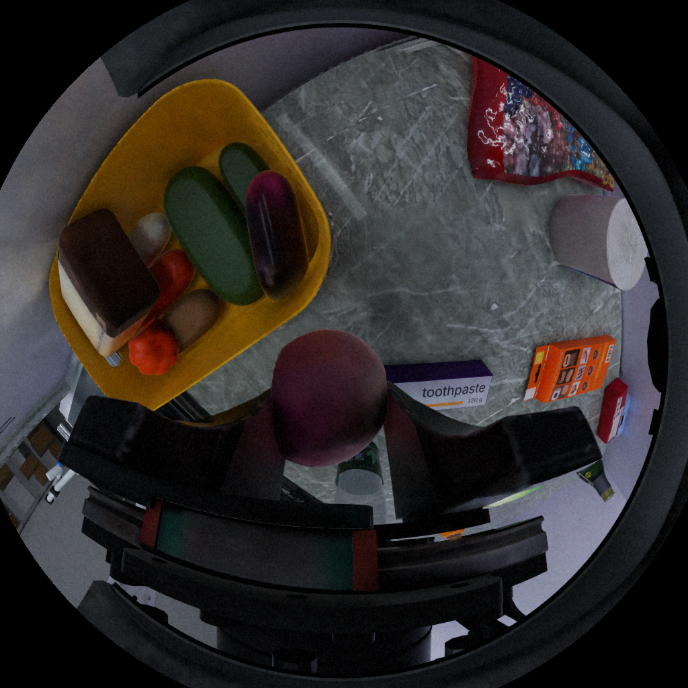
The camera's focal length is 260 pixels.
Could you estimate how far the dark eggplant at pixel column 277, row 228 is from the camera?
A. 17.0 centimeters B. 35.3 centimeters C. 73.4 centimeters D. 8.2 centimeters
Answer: A. 17.0 centimeters
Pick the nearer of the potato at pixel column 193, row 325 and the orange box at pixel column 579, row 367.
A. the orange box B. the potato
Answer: B. the potato
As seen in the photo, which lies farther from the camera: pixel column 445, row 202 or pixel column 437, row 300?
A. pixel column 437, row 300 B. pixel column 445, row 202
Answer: A. pixel column 437, row 300
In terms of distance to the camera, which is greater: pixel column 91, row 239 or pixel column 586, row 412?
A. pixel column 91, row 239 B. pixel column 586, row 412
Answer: B. pixel column 586, row 412
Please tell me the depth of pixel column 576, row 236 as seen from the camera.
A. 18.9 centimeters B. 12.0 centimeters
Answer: A. 18.9 centimeters
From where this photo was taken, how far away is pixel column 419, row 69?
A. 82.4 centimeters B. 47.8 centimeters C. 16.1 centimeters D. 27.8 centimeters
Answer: C. 16.1 centimeters
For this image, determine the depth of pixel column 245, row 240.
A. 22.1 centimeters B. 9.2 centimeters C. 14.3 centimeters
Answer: A. 22.1 centimeters
